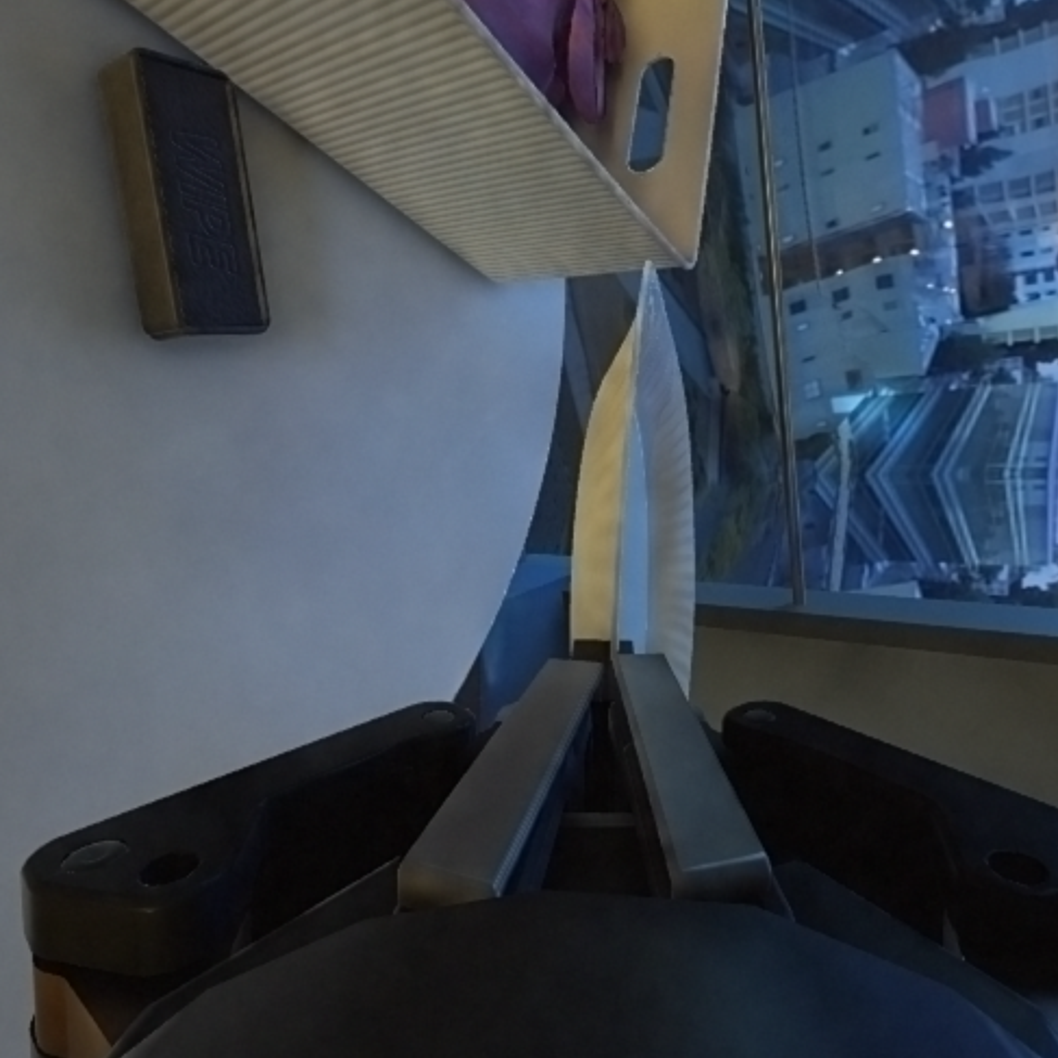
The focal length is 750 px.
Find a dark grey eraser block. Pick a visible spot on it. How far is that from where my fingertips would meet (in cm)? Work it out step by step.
Where the fingertips would meet: pixel (603, 686), depth ≈ 17.1 cm
Dark grey eraser block: pixel (207, 200), depth ≈ 35.6 cm
Forward = object depth - fingertip depth = 35.6 - 17.1 = 18.5 cm
Right of the fingertips ≈ -19.0 cm
Down from the fingertips ≈ -17.4 cm
Straight-line distance = sqrt(forward^2 + right^2 + down^2) = sqrt(18.5^2 + (-19.0)^2 + (-17.4)^2) = 31.7 cm
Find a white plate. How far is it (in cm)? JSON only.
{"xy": [624, 600], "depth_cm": 26.5}
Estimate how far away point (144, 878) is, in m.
0.080
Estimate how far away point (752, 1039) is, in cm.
3.1
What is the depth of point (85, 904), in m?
0.076
